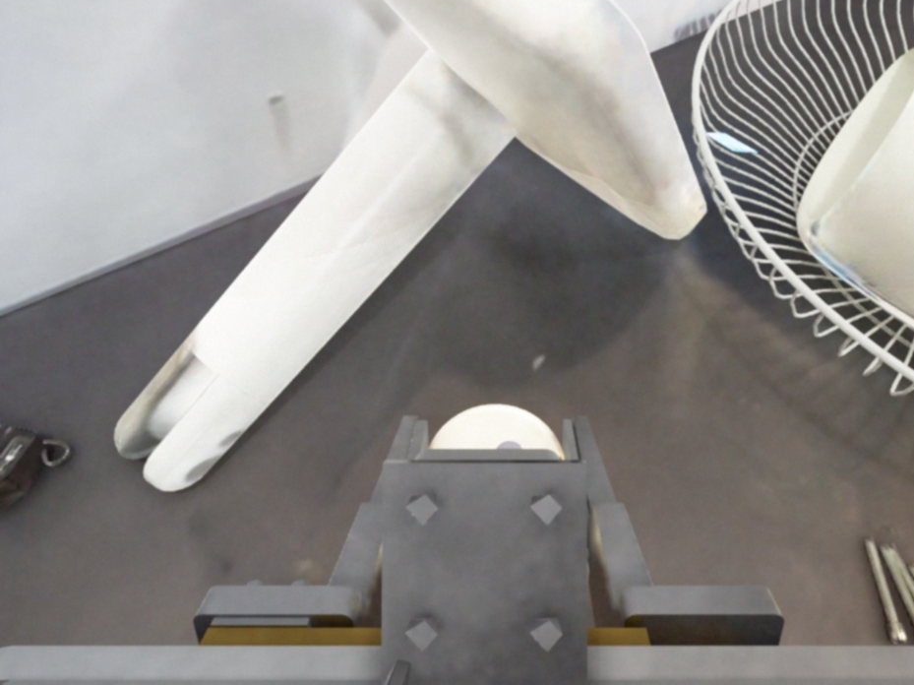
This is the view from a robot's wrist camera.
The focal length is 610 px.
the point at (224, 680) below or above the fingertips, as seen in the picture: below
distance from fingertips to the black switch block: 11 in
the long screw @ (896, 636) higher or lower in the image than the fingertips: lower
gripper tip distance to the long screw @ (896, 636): 9 in
